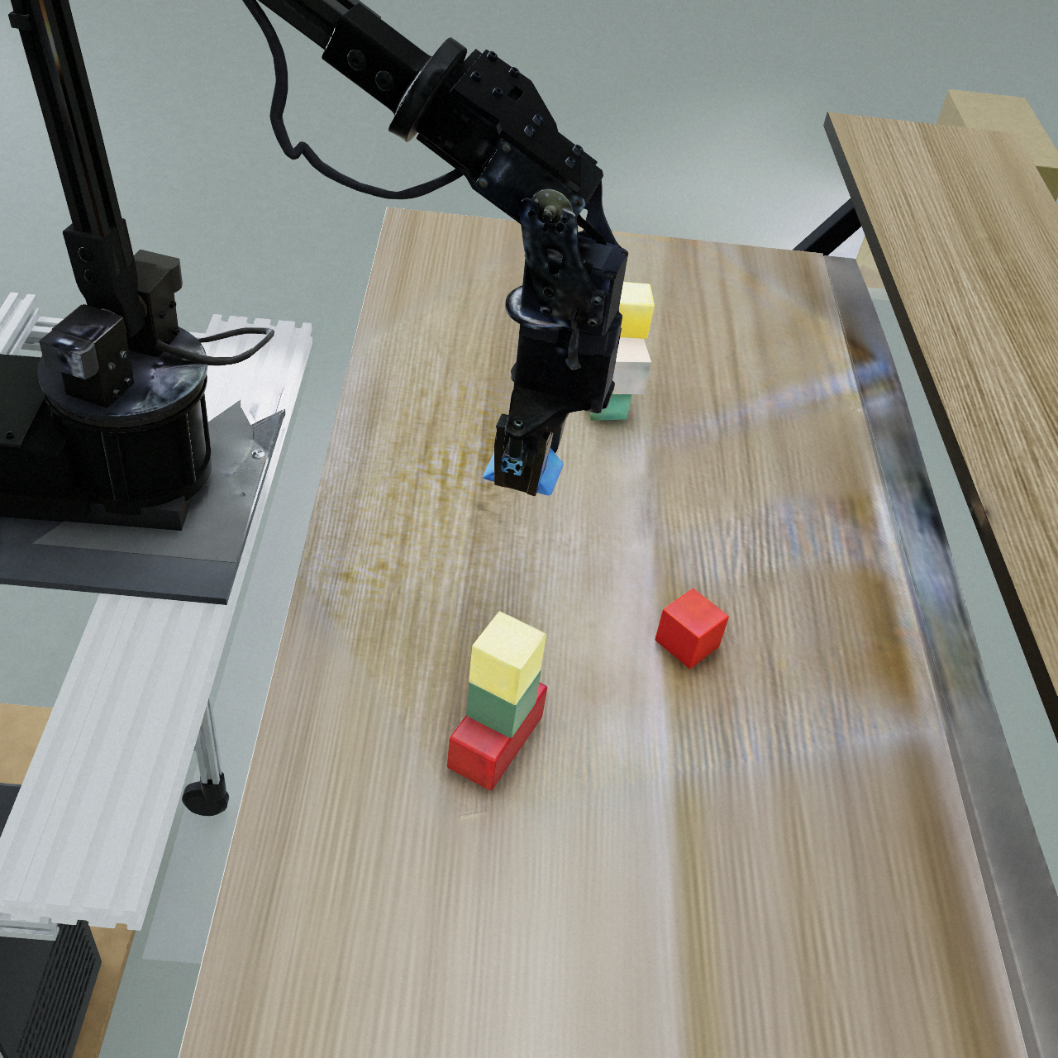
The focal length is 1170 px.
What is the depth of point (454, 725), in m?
0.672
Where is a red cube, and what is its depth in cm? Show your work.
Position in the image: (691, 642)
Endpoints: (670, 653), (712, 602)
Apparent size = √((712 - 670)² + (653 - 602)²) = 66 px
Real size ≈ 4.1 cm
Depth = focal length × real size / apparent size = 1170 × 4.1 / 66 = 72.7 cm
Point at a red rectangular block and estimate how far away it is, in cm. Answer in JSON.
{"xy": [480, 746], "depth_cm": 62.7}
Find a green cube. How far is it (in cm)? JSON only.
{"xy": [490, 707], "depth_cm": 62.3}
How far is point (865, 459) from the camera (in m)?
0.880
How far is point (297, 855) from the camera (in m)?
0.605
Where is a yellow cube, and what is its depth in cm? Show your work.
Position in the image: (509, 643)
Endpoints: (489, 692), (523, 622)
Apparent size = √((523 - 489)² + (692 - 622)²) = 78 px
Real size ≈ 4.1 cm
Depth = focal length × real size / apparent size = 1170 × 4.1 / 78 = 61.5 cm
